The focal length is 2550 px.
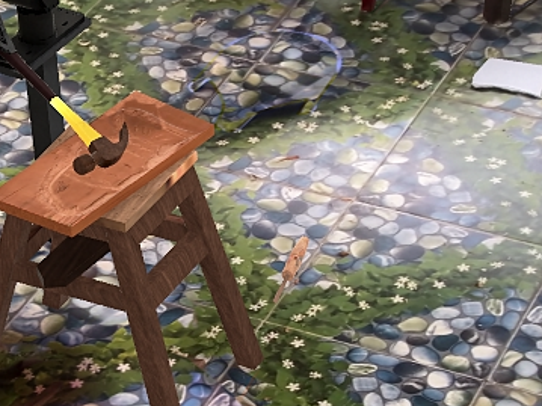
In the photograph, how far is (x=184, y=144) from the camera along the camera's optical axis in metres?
4.11

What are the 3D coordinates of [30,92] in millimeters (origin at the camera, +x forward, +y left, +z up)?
(4472, 422, 194)

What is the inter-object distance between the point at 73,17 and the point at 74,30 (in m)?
0.03

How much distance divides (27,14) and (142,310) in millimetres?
628

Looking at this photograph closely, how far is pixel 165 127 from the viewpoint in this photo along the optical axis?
415.5 cm

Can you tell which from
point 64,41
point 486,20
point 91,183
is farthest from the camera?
point 486,20

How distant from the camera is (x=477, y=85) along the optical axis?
16.557 feet

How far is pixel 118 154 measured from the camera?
3.99 metres

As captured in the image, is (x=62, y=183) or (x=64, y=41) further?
(x=64, y=41)

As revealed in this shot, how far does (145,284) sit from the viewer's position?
404.5 centimetres

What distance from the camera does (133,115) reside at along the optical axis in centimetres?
419.0

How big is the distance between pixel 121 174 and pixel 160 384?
346mm

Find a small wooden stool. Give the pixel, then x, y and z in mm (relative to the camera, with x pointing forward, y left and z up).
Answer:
[169, 184], at (4075, 162, 29)

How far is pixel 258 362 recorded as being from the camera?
4347 millimetres

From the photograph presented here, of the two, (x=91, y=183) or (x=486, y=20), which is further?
(x=486, y=20)

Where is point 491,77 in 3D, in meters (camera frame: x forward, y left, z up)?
(5.062, -0.438, 0.249)

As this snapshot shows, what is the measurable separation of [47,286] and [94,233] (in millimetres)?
124

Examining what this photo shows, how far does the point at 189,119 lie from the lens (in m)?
4.17
